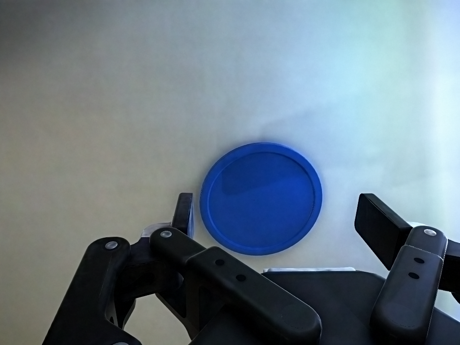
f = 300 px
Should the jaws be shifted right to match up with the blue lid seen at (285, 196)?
Yes.
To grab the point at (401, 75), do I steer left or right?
Right.
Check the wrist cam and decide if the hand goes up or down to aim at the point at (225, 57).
Up.
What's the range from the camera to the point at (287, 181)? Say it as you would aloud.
Eighteen centimetres.
